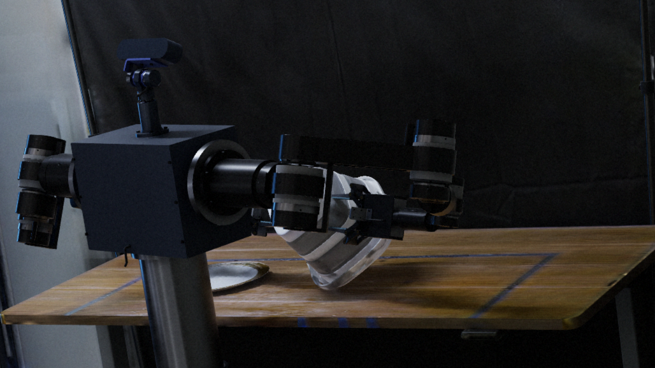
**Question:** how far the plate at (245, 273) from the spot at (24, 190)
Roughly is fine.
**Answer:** about 0.7 meters

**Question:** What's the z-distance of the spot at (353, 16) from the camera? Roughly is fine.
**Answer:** about 4.5 meters

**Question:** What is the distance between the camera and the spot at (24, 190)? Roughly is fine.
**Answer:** about 3.8 meters

